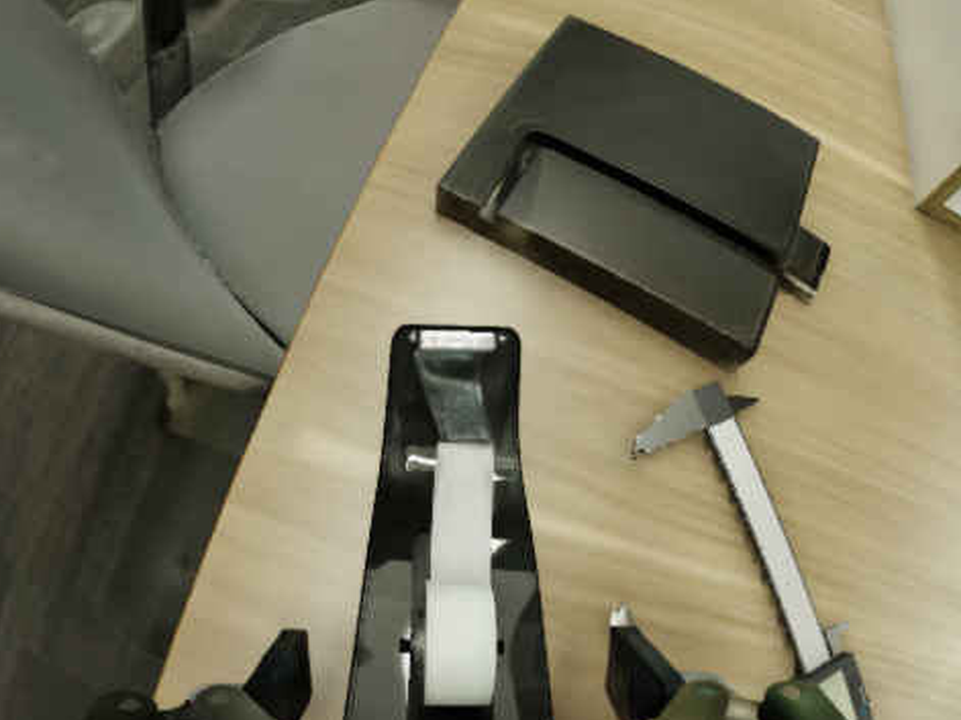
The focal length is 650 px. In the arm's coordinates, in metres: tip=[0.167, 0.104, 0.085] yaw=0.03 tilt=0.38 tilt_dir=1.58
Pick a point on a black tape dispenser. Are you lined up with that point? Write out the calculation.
Black tape dispenser: pixel (460, 545)
Going straight down, the gripper lands at: (455, 640)
Offset right in the picture ≈ 0.002 m
Offset up in the picture ≈ 0.029 m
Picture right, in the arm's axes = (cos(yaw), sin(yaw)) = (cos(0.03), sin(0.03)) = (1.000, 0.030)
Picture up, in the arm's axes = (-sin(yaw), cos(yaw)) = (-0.030, 1.000)
Move = offset right × picture right + offset up × picture up = 0.002 × (1.000, 0.030) + 0.029 × (-0.030, 1.000) = (0.001, 0.029) m
Goal = tip + move = (0.167, 0.104) + (0.001, 0.029) = (0.168, 0.133) m
Length of the move = √(0.001² + 0.029²) = 0.029 m
Lined up (within 0.02 m)? 0.029 ≥ 0.02, so no
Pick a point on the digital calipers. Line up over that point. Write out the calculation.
Digital calipers: pixel (817, 661)
Going straight down, the gripper lands at: (455, 640)
Offset right in the picture ≈ 0.159 m
Offset up in the picture ≈ -0.024 m
Picture right, in the arm's axes = (cos(yaw), sin(yaw)) = (cos(0.03), sin(0.03)) = (1.000, 0.030)
Picture up, in the arm's axes = (-sin(yaw), cos(yaw)) = (-0.030, 1.000)
Move = offset right × picture right + offset up × picture up = 0.159 × (1.000, 0.030) + (-0.024) × (-0.030, 1.000) = (0.160, -0.019) m
Goal = tip + move = (0.167, 0.104) + (0.160, -0.019) = (0.327, 0.085) m
Length of the move = √(0.160² + (-0.019)²) = 0.161 m
Already lined up (within 0.02 m)? 0.161 ≥ 0.02, so no
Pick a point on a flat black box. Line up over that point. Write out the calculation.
Flat black box: pixel (594, 115)
Going straight down, the gripper lands at: (455, 640)
Offset right in the picture ≈ 0.072 m
Offset up in the picture ≈ 0.229 m
Picture right, in the arm's axes = (cos(yaw), sin(yaw)) = (cos(0.03), sin(0.03)) = (1.000, 0.030)
Picture up, in the arm's axes = (-sin(yaw), cos(yaw)) = (-0.030, 1.000)
Move = offset right × picture right + offset up × picture up = 0.072 × (1.000, 0.030) + 0.229 × (-0.030, 1.000) = (0.065, 0.231) m
Goal = tip + move = (0.167, 0.104) + (0.065, 0.231) = (0.232, 0.335) m
Length of the move = √(0.065² + 0.231²) = 0.240 m
Already lined up (within 0.02 m)? 0.240 ≥ 0.02, so no
